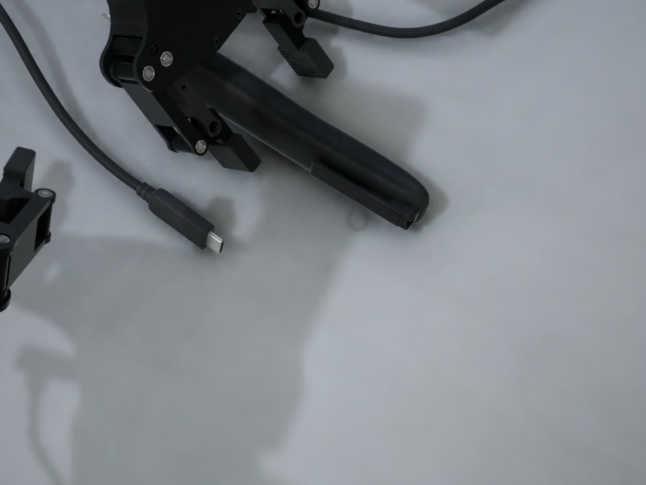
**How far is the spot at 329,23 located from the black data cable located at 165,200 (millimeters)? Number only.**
114

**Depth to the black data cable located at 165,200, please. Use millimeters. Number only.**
1067

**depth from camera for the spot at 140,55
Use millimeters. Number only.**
1026

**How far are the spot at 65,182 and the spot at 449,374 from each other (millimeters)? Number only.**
179

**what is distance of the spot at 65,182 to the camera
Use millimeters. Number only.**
1084

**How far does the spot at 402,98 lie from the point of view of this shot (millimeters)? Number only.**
1106

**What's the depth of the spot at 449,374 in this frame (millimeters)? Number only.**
1056

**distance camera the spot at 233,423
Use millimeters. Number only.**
1044

